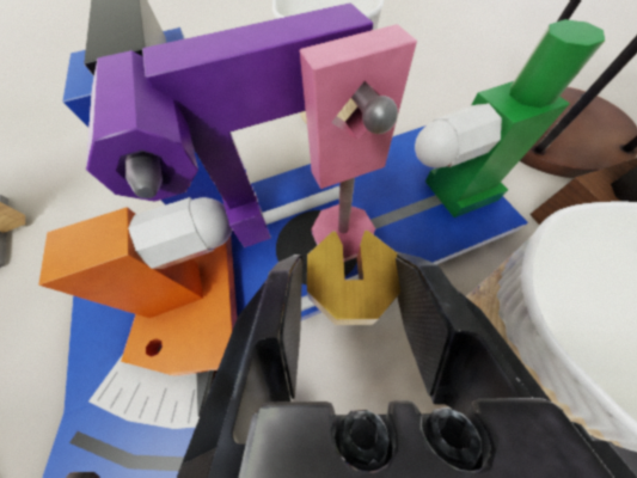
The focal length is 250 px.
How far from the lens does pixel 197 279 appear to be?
0.450 ft

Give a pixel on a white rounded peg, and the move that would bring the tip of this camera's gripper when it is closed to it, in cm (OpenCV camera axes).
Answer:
(202, 227), offset (-5.7, -1.1, -1.3)

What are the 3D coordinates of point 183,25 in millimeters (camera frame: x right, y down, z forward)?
(-185, -292, 343)

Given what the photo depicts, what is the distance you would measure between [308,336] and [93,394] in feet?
0.37

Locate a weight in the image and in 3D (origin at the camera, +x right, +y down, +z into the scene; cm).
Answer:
(331, 283), at (0.5, 1.7, 9.5)

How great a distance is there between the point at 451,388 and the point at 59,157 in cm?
33.9

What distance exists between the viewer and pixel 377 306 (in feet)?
0.30

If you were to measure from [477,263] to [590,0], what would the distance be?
0.43 metres

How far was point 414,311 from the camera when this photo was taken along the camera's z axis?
0.08 meters

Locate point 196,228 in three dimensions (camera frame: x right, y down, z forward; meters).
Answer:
(-0.046, -0.004, 0.093)

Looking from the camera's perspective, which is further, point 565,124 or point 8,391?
point 565,124

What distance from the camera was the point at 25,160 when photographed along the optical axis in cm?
22.9

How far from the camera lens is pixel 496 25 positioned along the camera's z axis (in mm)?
301

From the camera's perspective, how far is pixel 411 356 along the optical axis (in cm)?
13.9

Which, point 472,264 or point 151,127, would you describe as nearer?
point 151,127

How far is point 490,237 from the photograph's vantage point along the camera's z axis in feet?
0.51

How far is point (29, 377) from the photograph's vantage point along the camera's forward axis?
0.469ft

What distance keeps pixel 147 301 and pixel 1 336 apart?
0.13m

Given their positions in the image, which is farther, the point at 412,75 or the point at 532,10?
the point at 532,10
